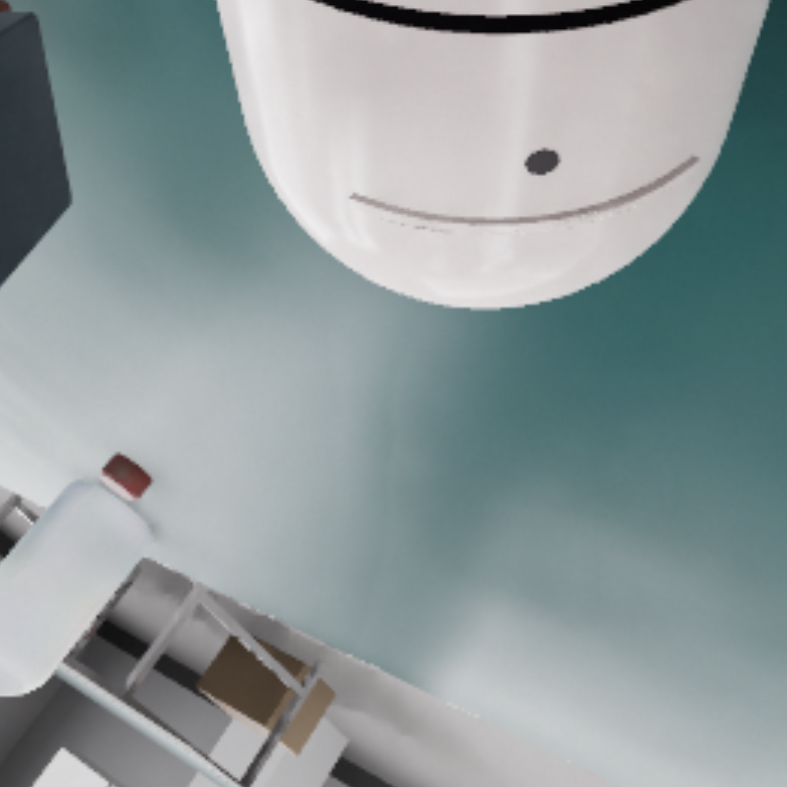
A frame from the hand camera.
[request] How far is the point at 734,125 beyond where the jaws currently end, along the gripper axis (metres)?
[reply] 0.053m
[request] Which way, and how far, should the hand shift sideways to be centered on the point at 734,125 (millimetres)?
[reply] 44mm right
